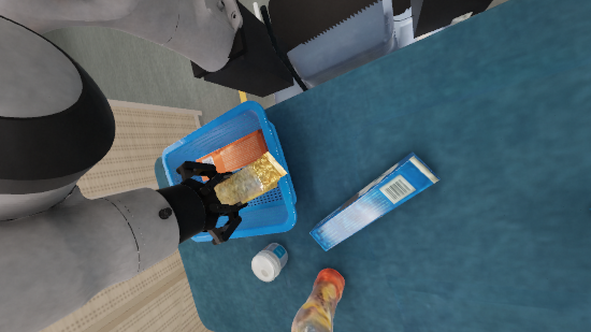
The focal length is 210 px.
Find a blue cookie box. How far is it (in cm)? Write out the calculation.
Location: (336, 226)
Edges: (320, 245), (426, 165)
Apparent size = √((426 − 320)² + (245 − 165)²) = 133 px
Physical size ≈ 23.9 cm
Distance from the camera = focal length × physical size / apparent size = 210 × 23.9 / 133 = 37.7 cm
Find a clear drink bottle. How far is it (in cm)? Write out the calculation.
Location: (322, 306)
Edges: (300, 307), (334, 316)
Apparent size = √((334 − 300)² + (316 − 307)²) = 35 px
Physical size ≈ 6.4 cm
Distance from the camera = focal length × physical size / apparent size = 210 × 6.4 / 35 = 38.4 cm
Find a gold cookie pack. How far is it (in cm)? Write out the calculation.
Location: (261, 171)
Edges: (241, 169), (258, 195)
Apparent size = √((258 − 241)² + (195 − 169)²) = 31 px
Physical size ≈ 5.4 cm
Distance from the camera = focal length × physical size / apparent size = 210 × 5.4 / 31 = 36.6 cm
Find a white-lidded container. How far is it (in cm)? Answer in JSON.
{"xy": [282, 250], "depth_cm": 54.0}
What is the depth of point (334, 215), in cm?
41.8
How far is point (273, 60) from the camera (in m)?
0.63
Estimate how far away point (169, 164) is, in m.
0.57
